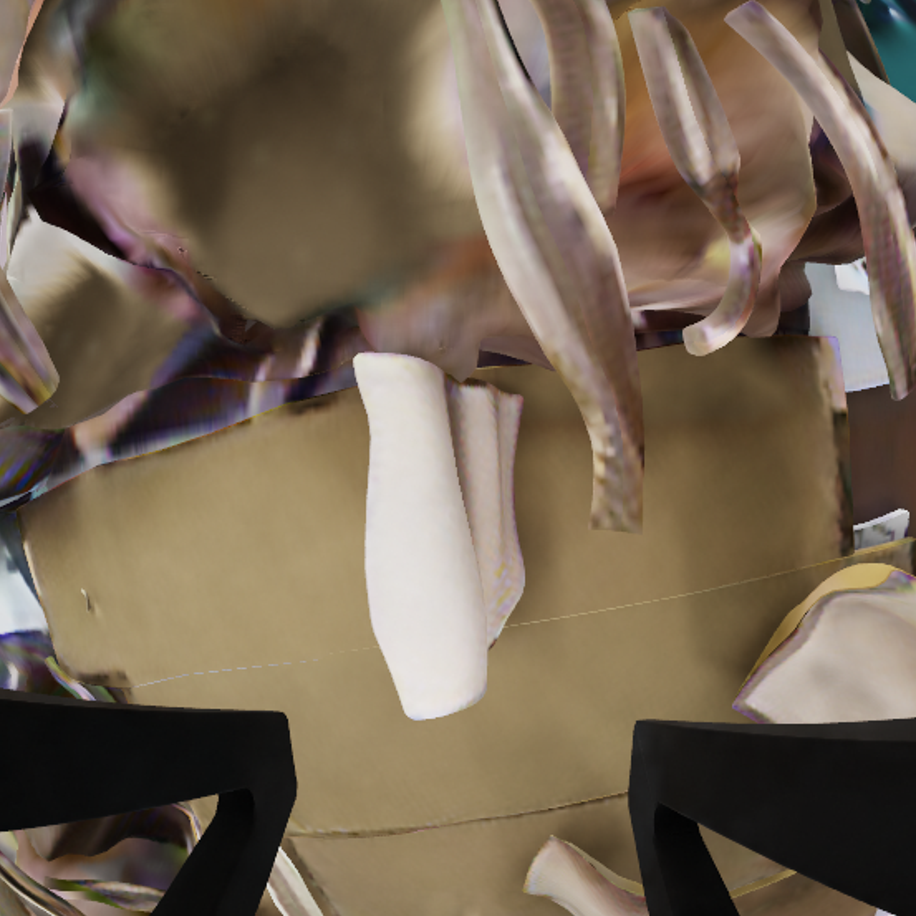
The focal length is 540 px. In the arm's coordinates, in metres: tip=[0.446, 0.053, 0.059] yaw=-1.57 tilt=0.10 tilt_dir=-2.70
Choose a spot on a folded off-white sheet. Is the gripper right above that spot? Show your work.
Folded off-white sheet: pixel (453, 593)
Where the gripper would land: (469, 620)
Error right in the picture ≈ -0.004 m
Error up in the picture ≈ 0.008 m
Picture right, in the arm's axes = (cos(yaw), sin(yaw)) = (cos(-1.57), sin(-1.57)) = (0.001, -1.000)
Picture up, in the arm's axes = (-sin(yaw), cos(yaw)) = (1.000, 0.001)
Move = error right · picture right + error up · picture up = -0.004 · (0.001, -1.000) + 0.008 · (1.000, 0.001) = (0.008, 0.004) m
Goal = tip + move = (0.446, 0.053) + (0.008, 0.004) = (0.454, 0.057) m
Distance to move = √(0.008² + 0.004²) = 0.009 m
Lined up (within 0.02 m)? 0.009 < 0.02, so yes
